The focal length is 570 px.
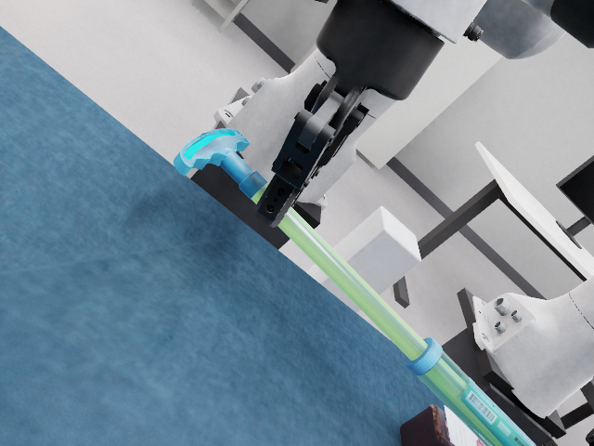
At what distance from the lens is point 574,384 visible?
0.80 meters

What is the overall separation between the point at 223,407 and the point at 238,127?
0.38 meters

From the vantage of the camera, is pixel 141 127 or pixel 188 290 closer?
pixel 188 290

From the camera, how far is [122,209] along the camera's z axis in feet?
1.52

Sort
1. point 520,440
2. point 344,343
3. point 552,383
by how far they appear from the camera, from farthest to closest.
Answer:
point 552,383
point 344,343
point 520,440

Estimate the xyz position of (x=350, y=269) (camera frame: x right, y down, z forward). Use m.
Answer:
(0.041, 0.036, 0.434)

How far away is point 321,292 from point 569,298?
0.41m

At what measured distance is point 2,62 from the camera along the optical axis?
0.48m

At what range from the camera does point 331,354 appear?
1.783 ft

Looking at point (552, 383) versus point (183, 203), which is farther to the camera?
point (552, 383)

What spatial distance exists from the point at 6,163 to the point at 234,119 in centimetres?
32.3

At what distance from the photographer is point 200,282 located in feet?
1.55

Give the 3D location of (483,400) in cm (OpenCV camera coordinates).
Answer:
(14.3, 13.7, 43.6)

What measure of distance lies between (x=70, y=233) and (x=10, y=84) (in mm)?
159

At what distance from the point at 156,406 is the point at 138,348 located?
0.04m

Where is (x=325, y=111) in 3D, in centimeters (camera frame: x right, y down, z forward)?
(1.8, -7.0, 35.5)

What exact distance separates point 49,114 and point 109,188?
3.26 inches

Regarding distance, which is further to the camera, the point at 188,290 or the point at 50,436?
the point at 188,290

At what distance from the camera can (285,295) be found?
0.56 meters

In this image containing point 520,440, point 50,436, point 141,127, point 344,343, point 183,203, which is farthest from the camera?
point 141,127

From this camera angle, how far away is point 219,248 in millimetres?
527

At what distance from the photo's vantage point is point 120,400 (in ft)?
1.10

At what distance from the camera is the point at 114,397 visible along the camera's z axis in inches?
13.22
